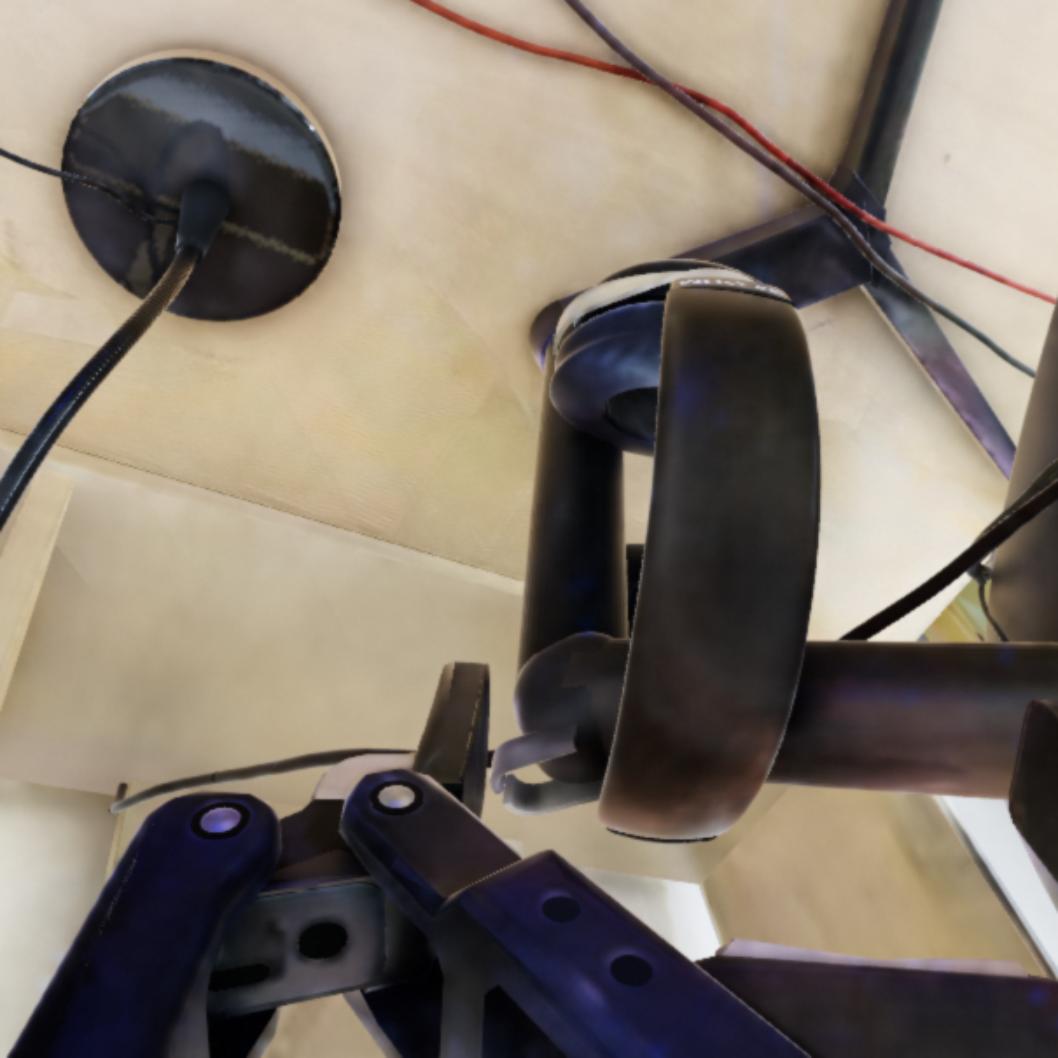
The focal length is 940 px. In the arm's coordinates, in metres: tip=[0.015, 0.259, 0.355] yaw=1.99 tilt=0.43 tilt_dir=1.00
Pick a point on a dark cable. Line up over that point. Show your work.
Dark cable: pixel (775, 165)
Going straight down, the gripper lands at: (473, 148)
Gap right in the picture ≈ 0.147 m
Gap up in the picture ≈ -0.002 m
Picture right, in the arm's axes = (cos(yaw), sin(yaw)) = (cos(1.99), sin(1.99)) = (-0.407, 0.913)
Picture up, in the arm's axes = (-sin(yaw), cos(yaw)) = (-0.913, -0.407)
Move = gap right × picture right + gap up × picture up = 0.147 × (-0.407, 0.913) + (-0.002) × (-0.913, -0.407) = (-0.058, 0.135) m
Goal = tip + move = (0.015, 0.259) + (-0.058, 0.135) = (-0.043, 0.394) m
Length of the move = √((-0.058)² + 0.135²) = 0.147 m
Lined up already (within 0.02 m)? 0.147 ≥ 0.02, so no
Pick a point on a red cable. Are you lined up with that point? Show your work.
Red cable: pixel (812, 179)
Going straight down, the gripper lands at: (473, 148)
Gap right in the picture ≈ 0.171 m
Gap up in the picture ≈ -0.011 m
Picture right, in the arm's axes = (cos(yaw), sin(yaw)) = (cos(1.99), sin(1.99)) = (-0.407, 0.913)
Picture up, in the arm's axes = (-sin(yaw), cos(yaw)) = (-0.913, -0.407)
Move = gap right × picture right + gap up × picture up = 0.171 × (-0.407, 0.913) + (-0.011) × (-0.913, -0.407) = (-0.060, 0.161) m
Goal = tip + move = (0.015, 0.259) + (-0.060, 0.161) = (-0.045, 0.420) m
Length of the move = √((-0.060)² + 0.161²) = 0.172 m
Lined up (within 0.02 m)? 0.172 ≥ 0.02, so no
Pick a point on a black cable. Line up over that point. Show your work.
Black cable: pixel (903, 602)
Going straight down, the gripper lands at: (473, 148)
Gap right in the picture ≈ 0.122 m
Gap up in the picture ≈ -0.094 m
Picture right, in the arm's axes = (cos(yaw), sin(yaw)) = (cos(1.99), sin(1.99)) = (-0.407, 0.913)
Picture up, in the arm's axes = (-sin(yaw), cos(yaw)) = (-0.913, -0.407)
Move = gap right × picture right + gap up × picture up = 0.122 × (-0.407, 0.913) + (-0.094) × (-0.913, -0.407) = (0.036, 0.150) m
Goal = tip + move = (0.015, 0.259) + (0.036, 0.150) = (0.051, 0.409) m
Length of the move = √(0.036² + 0.150²) = 0.154 m
Lined up already (within 0.02 m)? 0.154 ≥ 0.02, so no
